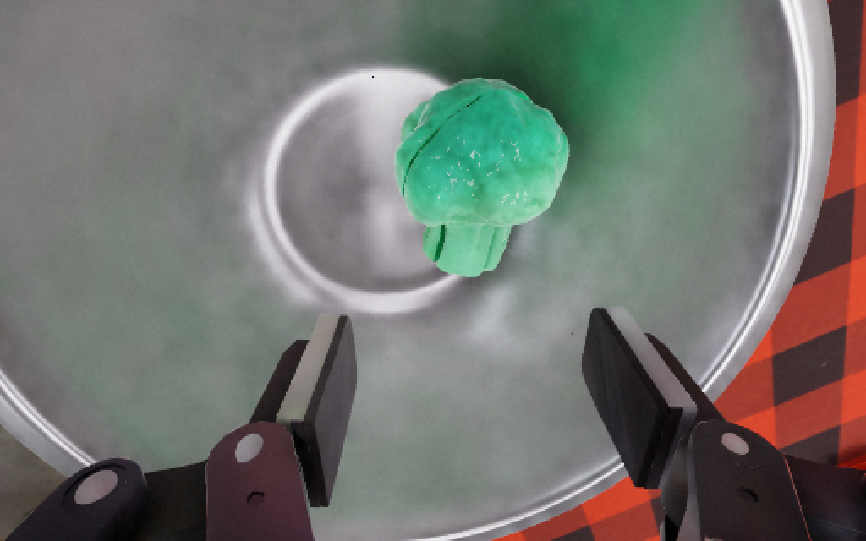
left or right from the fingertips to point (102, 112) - left
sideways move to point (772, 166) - 6.9cm to the right
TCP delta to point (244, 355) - 7.5cm to the left / 3.4cm down / 3.1cm forward
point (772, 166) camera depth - 10.5cm
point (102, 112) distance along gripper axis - 1.5cm
